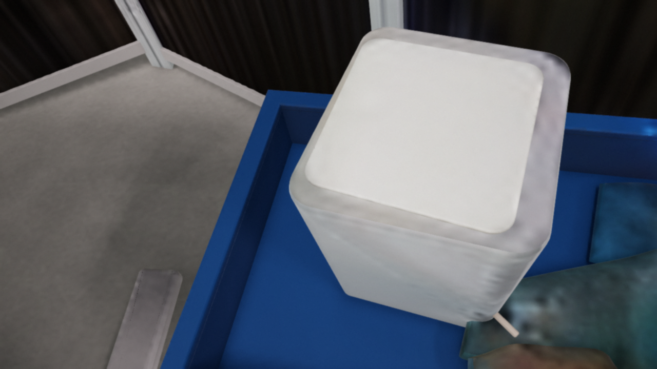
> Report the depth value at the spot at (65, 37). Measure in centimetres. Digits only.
103.7
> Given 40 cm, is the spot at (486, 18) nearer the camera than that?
no
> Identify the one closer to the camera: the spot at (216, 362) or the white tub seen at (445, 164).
white tub seen at (445, 164)
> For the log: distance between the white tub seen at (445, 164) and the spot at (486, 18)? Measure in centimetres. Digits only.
33.1
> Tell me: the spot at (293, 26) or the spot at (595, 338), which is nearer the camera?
spot at (595, 338)
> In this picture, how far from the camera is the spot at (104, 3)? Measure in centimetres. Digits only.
100.8
